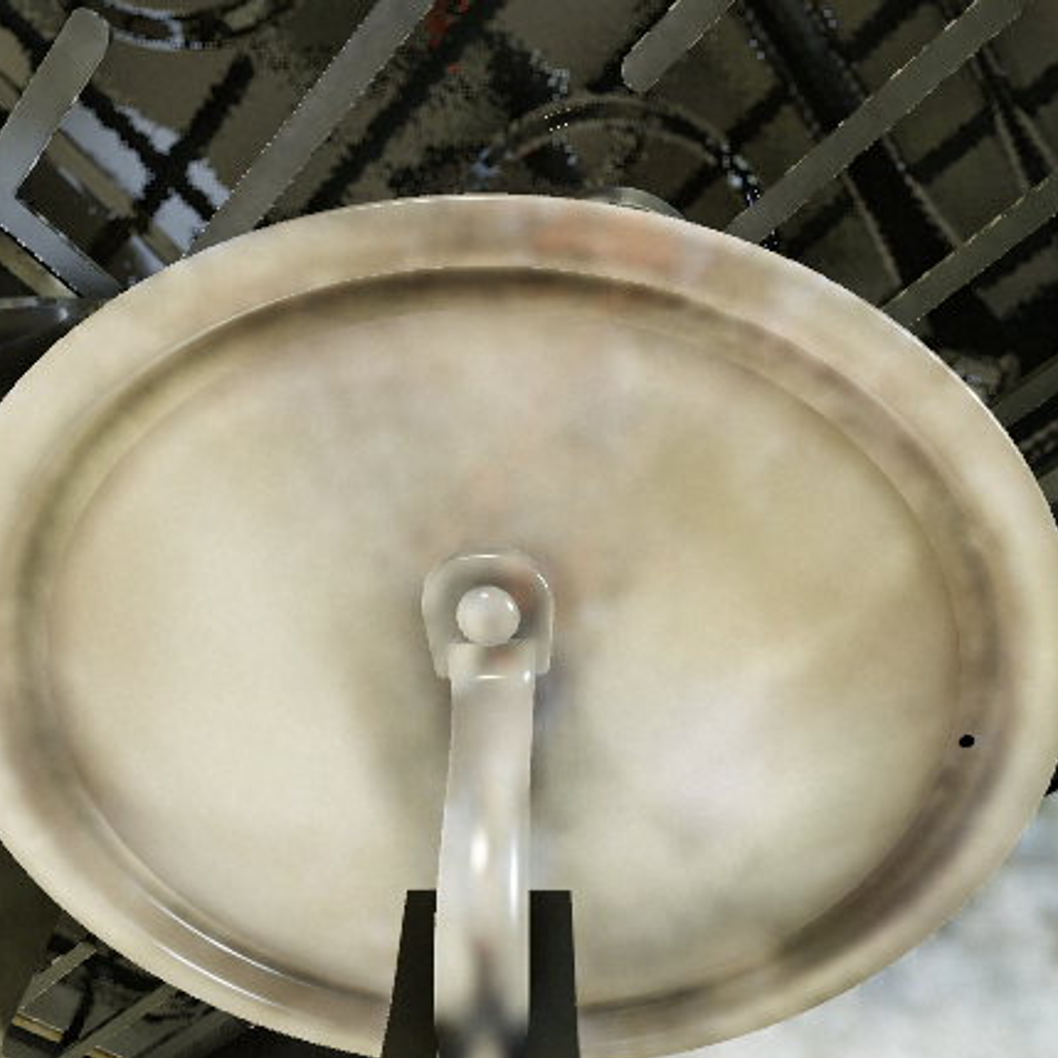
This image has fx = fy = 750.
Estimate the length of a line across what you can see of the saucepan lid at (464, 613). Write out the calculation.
Physical size ≈ 18.4 cm
Edges: (12, 387), (990, 877)
Apparent size = √((990 - 12)² + (877 - 387)²) = 1094 px
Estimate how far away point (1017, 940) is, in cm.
20.3
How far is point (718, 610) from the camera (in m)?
0.112
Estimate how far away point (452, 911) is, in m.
0.090
